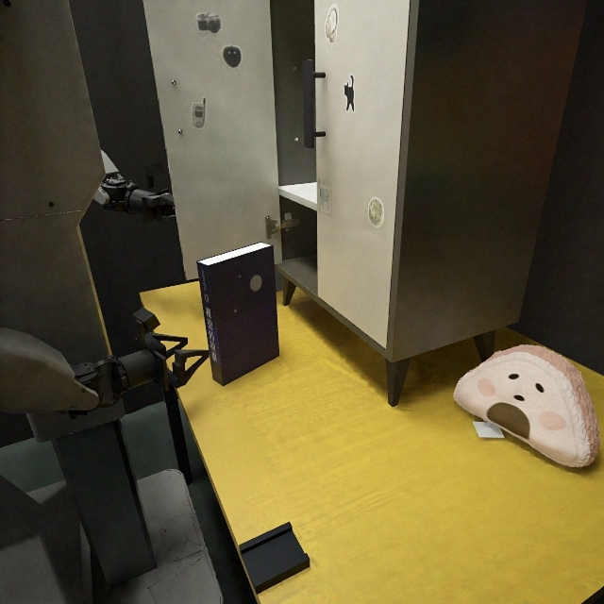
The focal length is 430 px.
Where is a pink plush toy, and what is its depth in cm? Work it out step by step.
Position in the image: (531, 384)
Edge pixels: (520, 439), (550, 350)
Apparent span = √((550 - 520)² + (439 - 350)²) = 94 px
True span ≈ 15.8 cm
Distance = focal length · true span / apparent span = 430 · 15.8 / 94 = 72.3 cm
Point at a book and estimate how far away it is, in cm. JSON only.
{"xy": [225, 296], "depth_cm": 83.0}
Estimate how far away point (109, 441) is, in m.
0.882
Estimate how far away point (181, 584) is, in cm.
103.3
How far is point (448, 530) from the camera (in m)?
0.587
